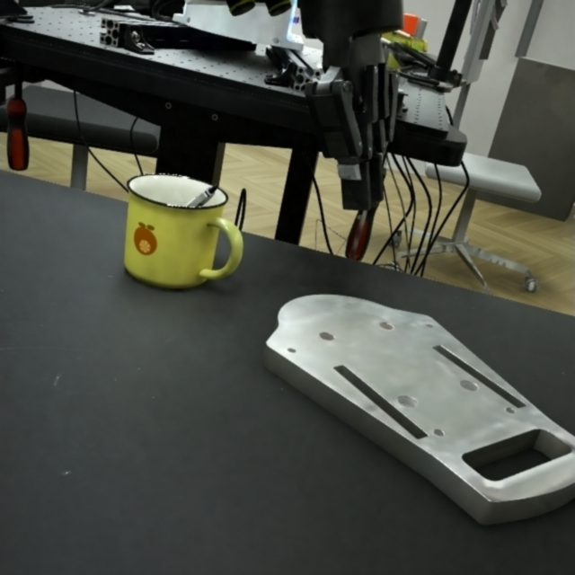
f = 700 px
1. Distance of the silver metal plate at 389,390 relative to the yellow cup at 173,239?
1. 478mm
2. 240mm
3. 339mm
2.
2. Quick one: depth of the silver metal plate at 389,390?
1. 1632mm
2. 1126mm
3. 536mm
4. 777mm
3.
3. How far does the camera sit from pixel 298,86?
1. 860mm
2. 464mm
3. 2960mm
4. 1596mm
1.
4. Determine the additional camera distance of pixel 220,367 over pixel 160,539.
1. 110mm
2. 174mm
3. 70mm
2.
5. Find the distance between pixel 367,377 and pixel 340,343.
1. 216mm
2. 134mm
3. 84mm
4. 52mm
4.
6. Could you estimate how far the yellow cup at 173,239 is from the camera?
1. 1128mm
2. 637mm
2.
7. quick check: pixel 340,343 or pixel 404,546 closer to cam?
1. pixel 340,343
2. pixel 404,546
2.
